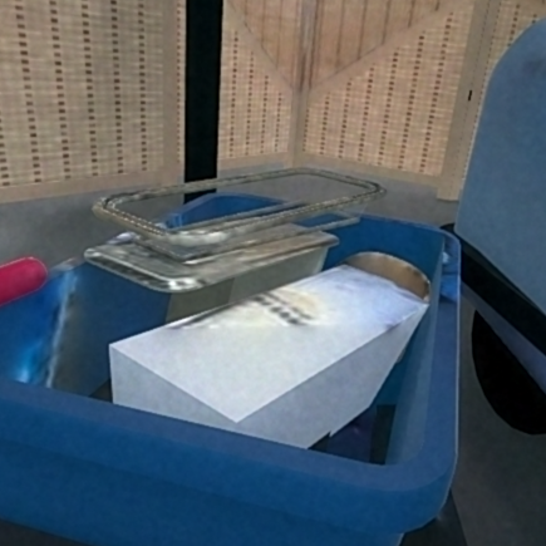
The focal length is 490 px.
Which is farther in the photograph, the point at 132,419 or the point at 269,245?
the point at 269,245

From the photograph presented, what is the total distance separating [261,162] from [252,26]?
370 mm

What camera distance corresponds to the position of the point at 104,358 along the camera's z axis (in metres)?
0.376

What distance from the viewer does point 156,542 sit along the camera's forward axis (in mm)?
245

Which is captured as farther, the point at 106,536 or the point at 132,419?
the point at 106,536

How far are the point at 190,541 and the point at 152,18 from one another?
108.0 centimetres

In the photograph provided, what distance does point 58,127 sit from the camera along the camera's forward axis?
0.994 metres

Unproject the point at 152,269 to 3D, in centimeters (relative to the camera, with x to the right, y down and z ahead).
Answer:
(-8.0, -0.3, 32.6)

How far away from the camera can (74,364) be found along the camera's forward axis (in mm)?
345

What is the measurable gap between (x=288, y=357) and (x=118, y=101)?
0.948 metres

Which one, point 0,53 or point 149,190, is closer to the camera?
point 149,190

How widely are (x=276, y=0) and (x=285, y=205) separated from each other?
1.074m

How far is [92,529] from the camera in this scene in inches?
9.97

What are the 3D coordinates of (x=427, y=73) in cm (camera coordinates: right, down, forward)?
(41.6, -53.8, 130.8)

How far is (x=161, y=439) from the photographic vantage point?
0.196 m

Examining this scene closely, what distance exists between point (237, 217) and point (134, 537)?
0.863 ft

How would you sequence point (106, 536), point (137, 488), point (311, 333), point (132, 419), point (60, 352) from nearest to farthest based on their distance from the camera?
point (132, 419), point (137, 488), point (106, 536), point (311, 333), point (60, 352)

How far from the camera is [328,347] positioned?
0.297 metres

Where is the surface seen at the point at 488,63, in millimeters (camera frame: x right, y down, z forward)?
(561, -545, 1260)

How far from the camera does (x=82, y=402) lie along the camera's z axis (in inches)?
8.29

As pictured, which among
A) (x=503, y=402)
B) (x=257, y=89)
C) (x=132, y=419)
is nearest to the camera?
(x=132, y=419)

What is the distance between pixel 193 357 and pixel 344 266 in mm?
180

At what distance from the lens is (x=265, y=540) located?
222 mm
